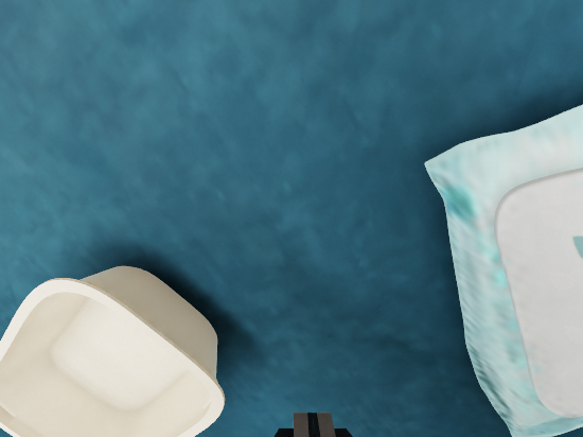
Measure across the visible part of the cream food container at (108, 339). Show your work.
Physical size ≈ 12.9 cm
Edges: (16, 311), (199, 432)
Apparent size = √((199 − 16)² + (432 − 311)²) = 219 px
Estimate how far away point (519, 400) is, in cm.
20.0
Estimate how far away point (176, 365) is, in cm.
28.6
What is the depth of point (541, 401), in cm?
19.0
